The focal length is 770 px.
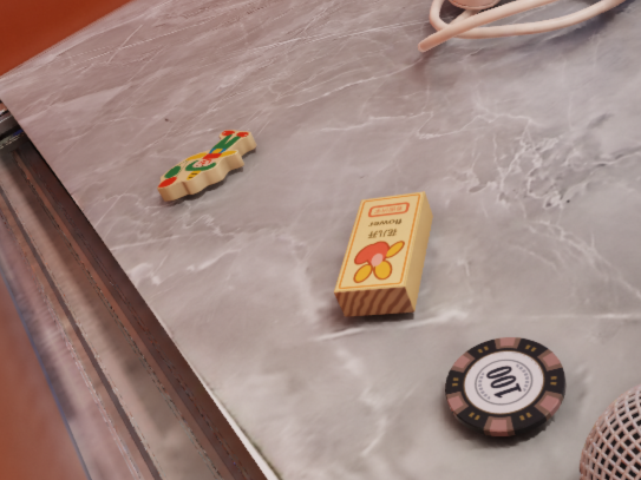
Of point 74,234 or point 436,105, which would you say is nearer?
point 436,105

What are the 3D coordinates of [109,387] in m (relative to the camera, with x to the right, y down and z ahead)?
(-0.115, 0.080, 0.413)

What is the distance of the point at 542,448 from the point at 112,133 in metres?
0.384

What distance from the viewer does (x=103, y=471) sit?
355mm

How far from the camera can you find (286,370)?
306 mm

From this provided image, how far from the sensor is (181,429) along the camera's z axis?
35.8cm

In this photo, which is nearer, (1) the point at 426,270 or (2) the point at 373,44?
(1) the point at 426,270

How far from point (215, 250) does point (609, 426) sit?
23.9 centimetres

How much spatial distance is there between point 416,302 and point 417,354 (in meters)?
0.023

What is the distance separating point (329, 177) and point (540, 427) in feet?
0.616

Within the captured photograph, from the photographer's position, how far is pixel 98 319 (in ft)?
1.473

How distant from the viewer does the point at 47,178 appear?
622 mm

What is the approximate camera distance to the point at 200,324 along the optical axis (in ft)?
1.136

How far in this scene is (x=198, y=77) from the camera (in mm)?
547

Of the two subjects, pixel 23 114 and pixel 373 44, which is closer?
pixel 373 44

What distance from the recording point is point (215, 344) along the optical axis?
33.3cm

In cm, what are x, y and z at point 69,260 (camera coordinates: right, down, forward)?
(-16.9, 1.3, 51.2)
